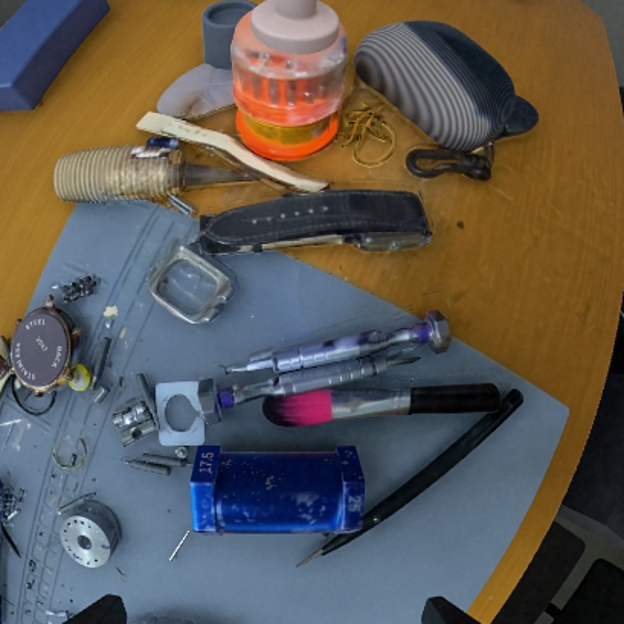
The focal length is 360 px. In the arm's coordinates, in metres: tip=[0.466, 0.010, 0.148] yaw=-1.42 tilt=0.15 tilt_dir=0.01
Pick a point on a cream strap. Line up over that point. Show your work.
Cream strap: at (189, 135)
Going straight down, the gripper lands at: (272, 531)
Error right in the picture ≈ -0.044 m
Error up in the picture ≈ 0.196 m
Picture right, in the arm's axes = (cos(yaw), sin(yaw)) = (cos(-1.42), sin(-1.42)) = (0.150, -0.989)
Picture up, in the arm's axes = (-sin(yaw), cos(yaw)) = (0.989, 0.150)
Move = error right * picture right + error up * picture up = -0.044 * (0.150, -0.989) + 0.196 * (0.989, 0.150) = (0.187, 0.073) m
New position = tip + move = (0.466, 0.010) + (0.187, 0.073) = (0.653, 0.083) m
Distance to move = sqrt(0.187^2 + 0.073^2) = 0.201 m
Lined up before moving (within 0.02 m)? 0.201 >= 0.02, so no
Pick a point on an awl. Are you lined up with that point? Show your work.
Awl: at (107, 185)
Going straight down, the gripper lands at: (272, 531)
Error right in the picture ≈ -0.083 m
Error up in the picture ≈ 0.161 m
Picture right, in the arm's axes = (cos(yaw), sin(yaw)) = (cos(-1.42), sin(-1.42)) = (0.150, -0.989)
Picture up, in the arm's axes = (-sin(yaw), cos(yaw)) = (0.989, 0.150)
Move = error right * picture right + error up * picture up = -0.083 * (0.150, -0.989) + 0.161 * (0.989, 0.150) = (0.147, 0.106) m
New position = tip + move = (0.466, 0.010) + (0.147, 0.106) = (0.613, 0.116) m
Distance to move = sqrt(0.147^2 + 0.106^2) = 0.181 m
Lined up (within 0.02 m)? 0.181 >= 0.02, so no
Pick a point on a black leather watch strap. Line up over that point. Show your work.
Black leather watch strap: at (354, 212)
Going straight down, the gripper lands at: (272, 531)
Error right in the picture ≈ 0.041 m
Error up in the picture ≈ 0.144 m
Picture right, in the arm's axes = (cos(yaw), sin(yaw)) = (cos(-1.42), sin(-1.42)) = (0.150, -0.989)
Picture up, in the arm's axes = (-sin(yaw), cos(yaw)) = (0.989, 0.150)
Move = error right * picture right + error up * picture up = 0.041 * (0.150, -0.989) + 0.144 * (0.989, 0.150) = (0.149, -0.019) m
New position = tip + move = (0.466, 0.010) + (0.149, -0.019) = (0.615, -0.009) m
Distance to move = sqrt(0.149^2 + (-0.019)^2) = 0.150 m
Lined up before moving (within 0.02 m)? 0.150 >= 0.02, so no
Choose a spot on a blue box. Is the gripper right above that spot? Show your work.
Blue box: at (51, 40)
Going straight down, the gripper lands at: (272, 531)
Error right in the picture ≈ -0.156 m
Error up in the picture ≈ 0.300 m
Picture right, in the arm's axes = (cos(yaw), sin(yaw)) = (cos(-1.42), sin(-1.42)) = (0.150, -0.989)
Picture up, in the arm's axes = (-sin(yaw), cos(yaw)) = (0.989, 0.150)
Move = error right * picture right + error up * picture up = -0.156 * (0.150, -0.989) + 0.300 * (0.989, 0.150) = (0.273, 0.199) m
New position = tip + move = (0.466, 0.010) + (0.273, 0.199) = (0.739, 0.209) m
Distance to move = sqrt(0.273^2 + 0.199^2) = 0.338 m
Lined up (within 0.02 m)? 0.338 >= 0.02, so no
